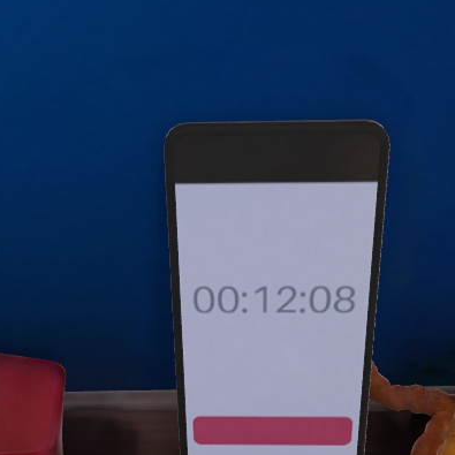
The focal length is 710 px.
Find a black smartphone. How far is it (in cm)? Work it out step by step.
Position in the image: (241, 213)
Opposite edges: (171, 308), (376, 308)
Span in pixels = 376 - 171 = 205 px
Actual span ≈ 7.4 cm
Depth = focal length * actual span / span in pixels = 710 * 7.4 / 205 = 25.6 cm
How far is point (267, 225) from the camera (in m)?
0.242
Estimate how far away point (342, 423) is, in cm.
27.5
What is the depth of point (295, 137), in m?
0.229
